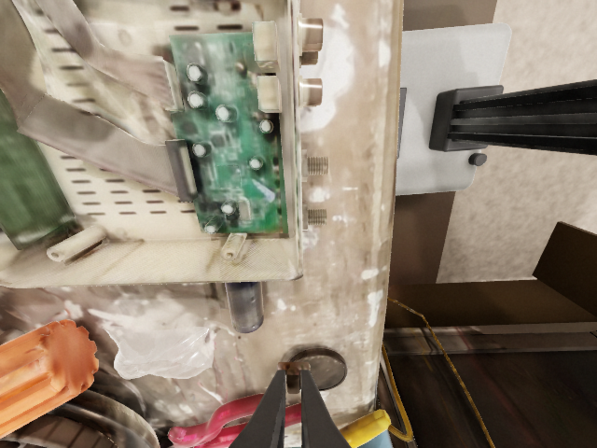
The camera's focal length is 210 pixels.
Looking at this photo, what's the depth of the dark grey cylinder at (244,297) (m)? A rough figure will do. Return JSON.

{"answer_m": 0.13}

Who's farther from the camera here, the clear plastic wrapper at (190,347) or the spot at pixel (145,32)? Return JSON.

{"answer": "clear plastic wrapper at (190,347)"}

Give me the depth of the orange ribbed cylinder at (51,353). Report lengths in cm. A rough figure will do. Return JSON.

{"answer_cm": 13}

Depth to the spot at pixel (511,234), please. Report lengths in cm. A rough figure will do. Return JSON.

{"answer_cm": 104}

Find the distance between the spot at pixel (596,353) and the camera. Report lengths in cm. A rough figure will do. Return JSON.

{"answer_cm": 48}

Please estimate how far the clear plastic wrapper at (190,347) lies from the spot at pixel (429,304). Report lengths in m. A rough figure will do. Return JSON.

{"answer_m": 1.14}

